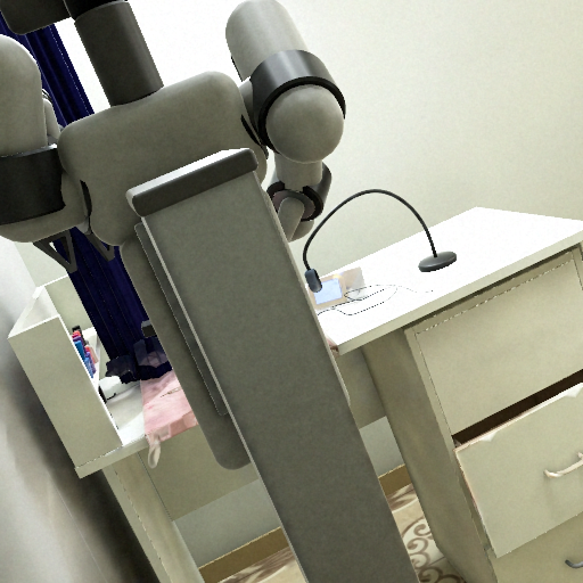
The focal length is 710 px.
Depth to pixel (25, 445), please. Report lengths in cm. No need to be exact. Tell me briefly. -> Estimated at 115 cm.
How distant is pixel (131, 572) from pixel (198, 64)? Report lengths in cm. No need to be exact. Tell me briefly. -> About 125 cm.
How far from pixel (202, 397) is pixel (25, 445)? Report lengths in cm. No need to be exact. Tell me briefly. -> Around 53 cm.
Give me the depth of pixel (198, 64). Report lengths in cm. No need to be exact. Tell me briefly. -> About 187 cm.
